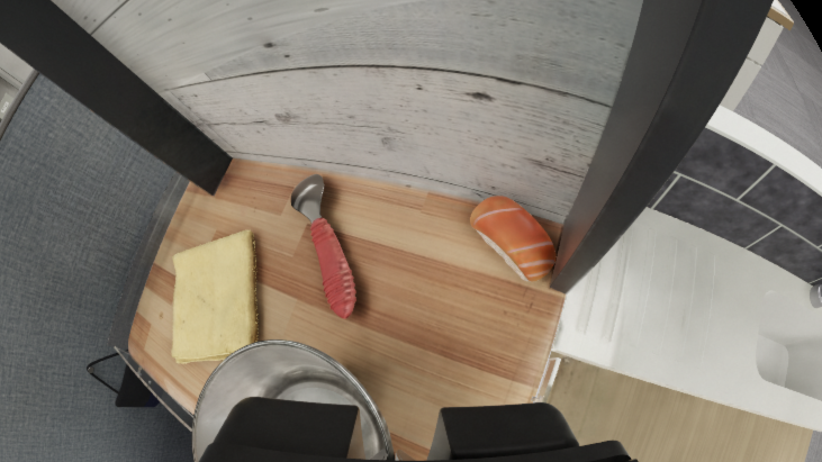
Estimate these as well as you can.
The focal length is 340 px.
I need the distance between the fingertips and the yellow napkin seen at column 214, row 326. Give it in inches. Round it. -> 8 inches
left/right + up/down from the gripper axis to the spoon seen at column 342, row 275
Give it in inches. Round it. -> left 1 inch / up 2 inches
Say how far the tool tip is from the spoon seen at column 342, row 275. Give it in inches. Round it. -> 5 inches
